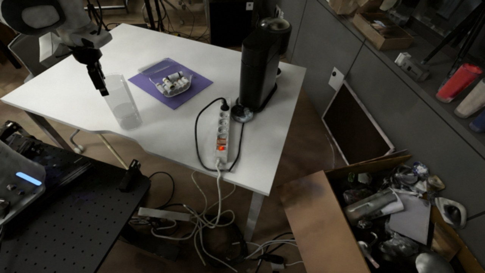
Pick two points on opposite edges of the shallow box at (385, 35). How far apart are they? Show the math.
Physical size ≈ 37.9 cm
Endpoints: (356, 13), (403, 49)
Apparent size = √((403 - 356)² + (49 - 13)²) = 59 px
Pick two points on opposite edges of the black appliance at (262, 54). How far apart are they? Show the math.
Physical size ≈ 42.9 cm
Endpoints: (247, 122), (271, 17)
Apparent size = √((271 - 247)² + (122 - 17)²) = 108 px
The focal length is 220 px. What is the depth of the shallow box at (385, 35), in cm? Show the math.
Distance from the camera = focal length × physical size / apparent size = 220 × 37.9 / 59 = 141.3 cm
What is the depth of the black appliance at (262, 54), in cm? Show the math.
Distance from the camera = focal length × physical size / apparent size = 220 × 42.9 / 108 = 87.4 cm
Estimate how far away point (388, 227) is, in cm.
100.2
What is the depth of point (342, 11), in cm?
161.8
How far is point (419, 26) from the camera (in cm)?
148.9
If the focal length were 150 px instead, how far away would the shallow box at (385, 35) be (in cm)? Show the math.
Distance from the camera = focal length × physical size / apparent size = 150 × 37.9 / 59 = 96.4 cm
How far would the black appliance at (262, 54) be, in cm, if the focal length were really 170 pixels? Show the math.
Distance from the camera = focal length × physical size / apparent size = 170 × 42.9 / 108 = 67.5 cm
